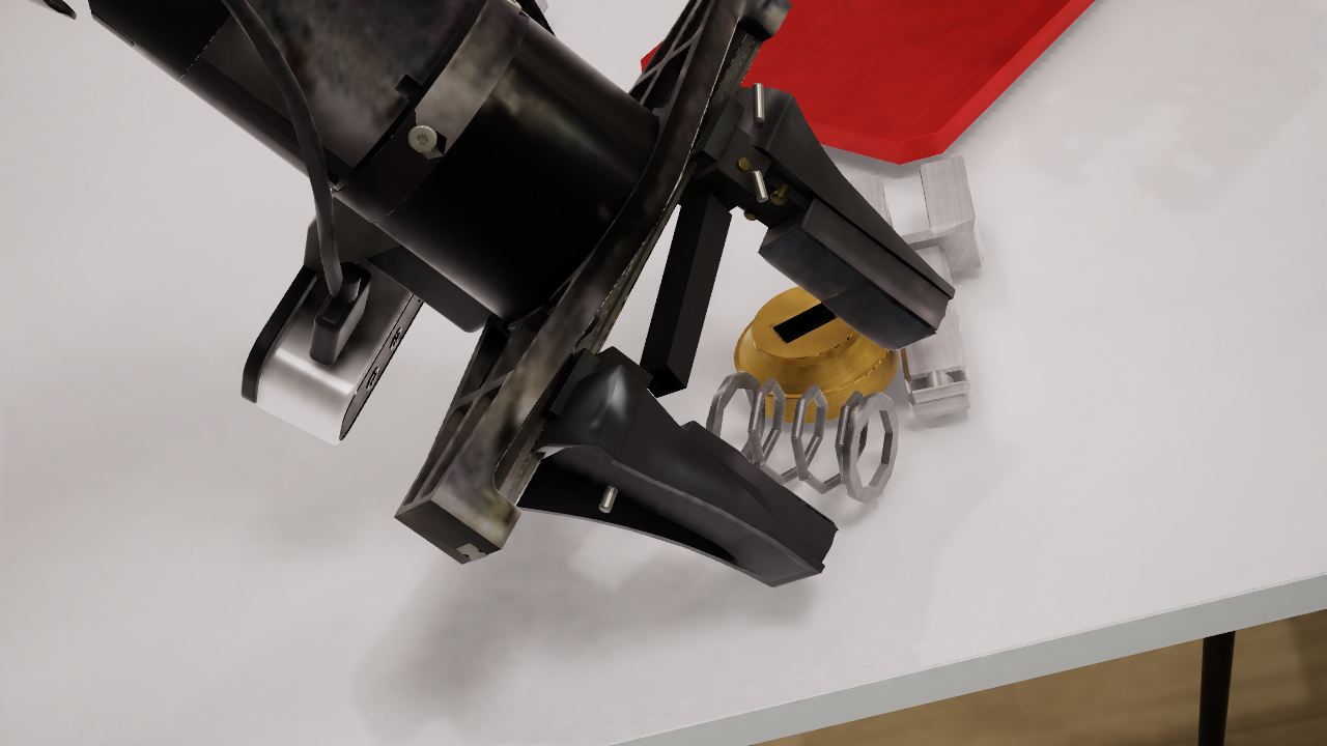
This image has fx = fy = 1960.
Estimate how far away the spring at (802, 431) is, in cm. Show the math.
True span ≈ 2.5 cm
Edge pixels: (791, 480), (814, 384)
Span in pixels = √((814 - 791)² + (480 - 384)²) = 99 px
Depth = focal length × true span / span in pixels = 1960 × 2.5 / 99 = 49.5 cm
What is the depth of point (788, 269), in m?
0.474
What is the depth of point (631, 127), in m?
0.425
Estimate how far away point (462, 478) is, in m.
0.401
